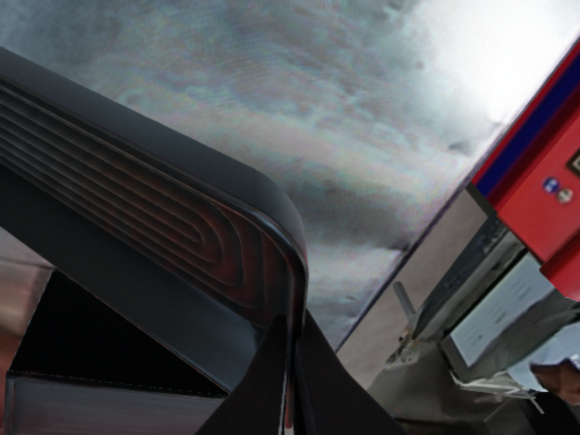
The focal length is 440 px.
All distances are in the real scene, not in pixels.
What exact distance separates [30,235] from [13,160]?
32 mm

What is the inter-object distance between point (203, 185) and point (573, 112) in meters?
0.764

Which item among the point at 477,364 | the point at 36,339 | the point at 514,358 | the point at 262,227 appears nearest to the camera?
the point at 262,227

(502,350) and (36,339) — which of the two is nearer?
(36,339)

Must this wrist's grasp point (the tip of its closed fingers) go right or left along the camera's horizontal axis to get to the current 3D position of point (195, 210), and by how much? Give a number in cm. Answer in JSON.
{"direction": "left", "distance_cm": 2.6}

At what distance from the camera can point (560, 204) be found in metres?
0.651

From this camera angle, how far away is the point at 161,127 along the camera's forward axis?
0.101 m

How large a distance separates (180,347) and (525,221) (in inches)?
26.82

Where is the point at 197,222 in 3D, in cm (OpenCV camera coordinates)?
(-2.6, 0.1, 12.5)

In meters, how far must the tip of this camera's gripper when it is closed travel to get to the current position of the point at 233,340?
0.045

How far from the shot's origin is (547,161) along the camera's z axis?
0.681 meters

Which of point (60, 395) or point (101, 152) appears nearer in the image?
point (101, 152)

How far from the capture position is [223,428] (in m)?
0.064

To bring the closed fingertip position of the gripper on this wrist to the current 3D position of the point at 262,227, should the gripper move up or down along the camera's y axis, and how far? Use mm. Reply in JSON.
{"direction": "up", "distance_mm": 28}

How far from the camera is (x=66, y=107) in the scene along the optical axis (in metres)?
0.090

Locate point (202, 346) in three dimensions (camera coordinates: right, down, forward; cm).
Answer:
(-3.1, 4.5, 15.5)

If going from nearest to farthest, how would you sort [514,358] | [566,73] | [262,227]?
[262,227]
[566,73]
[514,358]

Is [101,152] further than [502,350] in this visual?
No

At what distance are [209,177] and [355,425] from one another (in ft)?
0.152

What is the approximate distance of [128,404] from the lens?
305mm

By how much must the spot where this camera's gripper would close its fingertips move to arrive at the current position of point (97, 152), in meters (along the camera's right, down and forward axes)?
(-0.058, -0.049, 0.019)

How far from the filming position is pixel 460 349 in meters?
1.384

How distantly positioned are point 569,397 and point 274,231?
1.359 meters

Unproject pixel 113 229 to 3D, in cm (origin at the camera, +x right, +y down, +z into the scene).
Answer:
(-6.8, 0.5, 16.9)

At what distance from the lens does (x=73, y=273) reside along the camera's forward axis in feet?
0.583

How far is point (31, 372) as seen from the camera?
0.265m

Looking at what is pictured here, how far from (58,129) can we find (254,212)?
0.100m
